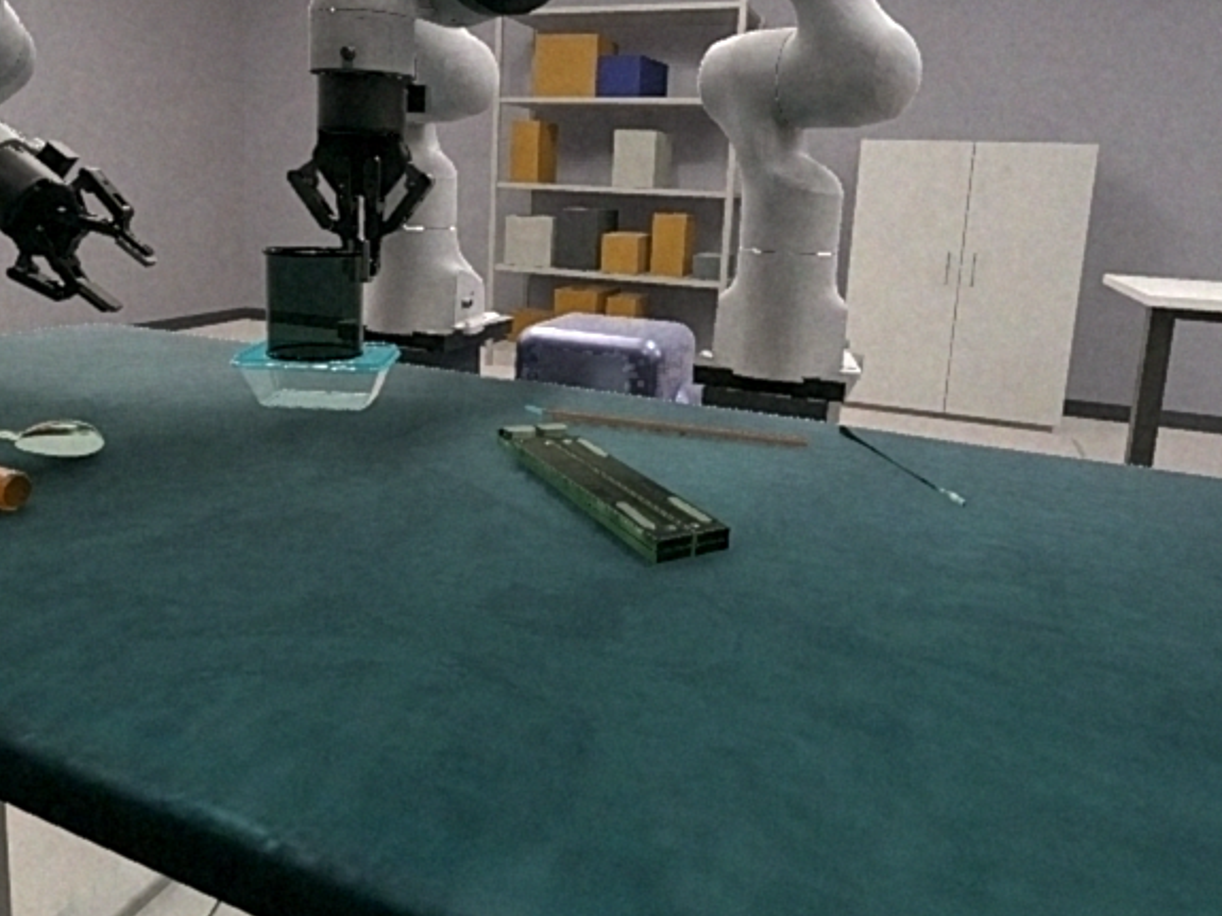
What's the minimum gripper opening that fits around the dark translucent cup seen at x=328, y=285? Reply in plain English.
That'd be about 8.2 cm.
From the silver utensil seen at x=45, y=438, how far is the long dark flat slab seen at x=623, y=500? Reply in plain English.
They're about 40.9 cm apart.
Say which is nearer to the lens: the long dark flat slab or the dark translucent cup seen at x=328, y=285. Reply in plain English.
The closer one is the long dark flat slab.
